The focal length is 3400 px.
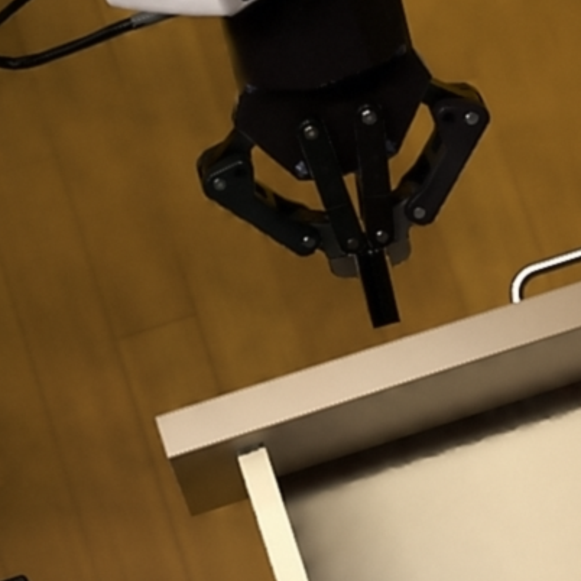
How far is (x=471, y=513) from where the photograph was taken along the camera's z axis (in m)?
1.518

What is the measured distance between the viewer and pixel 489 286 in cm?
225.9

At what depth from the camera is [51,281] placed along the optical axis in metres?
2.270

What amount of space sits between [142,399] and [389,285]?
2.647ft

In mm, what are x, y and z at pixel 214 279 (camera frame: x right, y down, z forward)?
(-51, -7, 2266)

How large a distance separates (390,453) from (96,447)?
740 mm

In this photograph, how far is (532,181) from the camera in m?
2.274

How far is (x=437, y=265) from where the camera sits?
89.11 inches

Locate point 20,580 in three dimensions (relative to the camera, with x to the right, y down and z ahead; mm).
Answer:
(-170, 183, 2144)

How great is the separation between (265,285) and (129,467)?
0.497 feet

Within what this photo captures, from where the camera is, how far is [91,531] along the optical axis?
223.2 cm

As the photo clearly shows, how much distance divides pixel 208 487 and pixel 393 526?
8.6 cm

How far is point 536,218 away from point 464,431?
75.5 cm

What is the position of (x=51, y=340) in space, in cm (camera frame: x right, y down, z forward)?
(-15.9, 3.3, 226.1)

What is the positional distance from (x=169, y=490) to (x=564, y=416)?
0.742 metres

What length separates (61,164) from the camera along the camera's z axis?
2.288 metres

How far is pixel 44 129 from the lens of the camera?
229.3 cm

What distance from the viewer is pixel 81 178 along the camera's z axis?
2285mm
